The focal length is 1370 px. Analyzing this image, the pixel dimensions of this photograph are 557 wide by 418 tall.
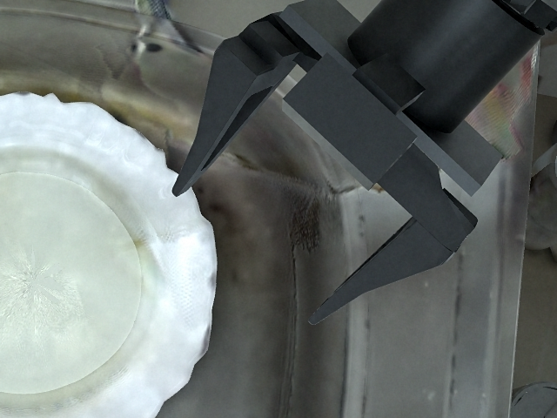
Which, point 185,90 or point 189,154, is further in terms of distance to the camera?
point 185,90

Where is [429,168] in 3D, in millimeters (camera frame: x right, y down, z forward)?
(58, -16, 530)

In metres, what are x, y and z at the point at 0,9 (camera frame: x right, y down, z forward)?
(-0.158, -0.113, 0.776)

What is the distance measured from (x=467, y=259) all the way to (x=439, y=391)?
79 mm

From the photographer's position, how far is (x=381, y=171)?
460mm

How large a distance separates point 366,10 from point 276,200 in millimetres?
134

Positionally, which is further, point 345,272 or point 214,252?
point 214,252

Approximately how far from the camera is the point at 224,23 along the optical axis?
80.0 centimetres

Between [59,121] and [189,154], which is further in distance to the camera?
[59,121]

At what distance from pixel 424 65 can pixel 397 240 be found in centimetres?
7.0

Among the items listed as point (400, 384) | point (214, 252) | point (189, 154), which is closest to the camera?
point (189, 154)

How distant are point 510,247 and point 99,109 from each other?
0.263 metres

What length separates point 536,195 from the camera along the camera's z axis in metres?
1.649

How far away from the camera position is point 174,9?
795mm

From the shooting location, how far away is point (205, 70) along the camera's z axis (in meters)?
0.815

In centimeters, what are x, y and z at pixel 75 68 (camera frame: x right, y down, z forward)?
(-12.4, -8.6, 83.8)

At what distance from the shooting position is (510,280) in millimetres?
788

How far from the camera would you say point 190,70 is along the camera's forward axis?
2.691ft

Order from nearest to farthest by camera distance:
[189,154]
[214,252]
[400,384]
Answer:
[189,154]
[400,384]
[214,252]

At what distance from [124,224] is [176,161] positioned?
5.5 centimetres

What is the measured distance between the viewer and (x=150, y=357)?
828 mm

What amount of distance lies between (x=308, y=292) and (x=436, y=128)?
1.031 ft

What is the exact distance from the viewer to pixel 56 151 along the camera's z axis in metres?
0.848
